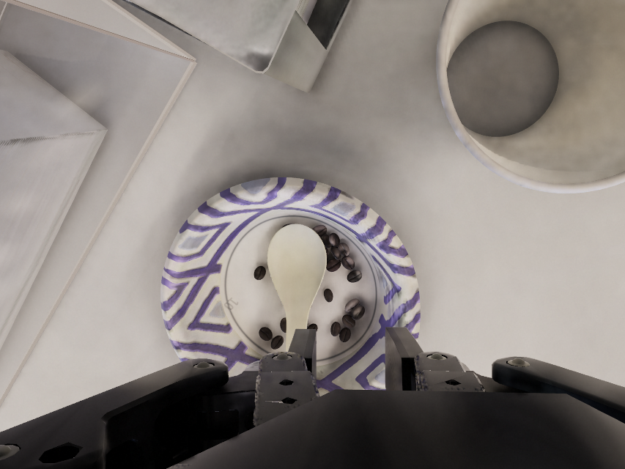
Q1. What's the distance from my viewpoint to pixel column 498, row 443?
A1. 2.6cm

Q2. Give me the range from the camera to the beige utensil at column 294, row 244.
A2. 28.3cm

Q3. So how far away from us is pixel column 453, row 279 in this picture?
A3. 28.0cm

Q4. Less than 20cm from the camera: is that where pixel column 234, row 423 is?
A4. Yes

